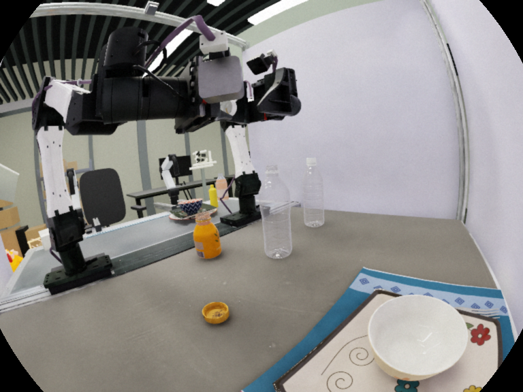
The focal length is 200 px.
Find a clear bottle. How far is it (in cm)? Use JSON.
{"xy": [278, 190], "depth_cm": 40.8}
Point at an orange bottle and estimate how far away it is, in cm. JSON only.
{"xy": [203, 242], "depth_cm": 45.1}
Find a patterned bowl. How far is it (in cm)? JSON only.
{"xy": [197, 203], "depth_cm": 80.2}
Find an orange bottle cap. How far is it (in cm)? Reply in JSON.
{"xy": [214, 311], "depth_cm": 27.5}
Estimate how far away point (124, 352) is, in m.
0.17
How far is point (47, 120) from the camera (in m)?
0.23
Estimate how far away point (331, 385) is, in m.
0.13
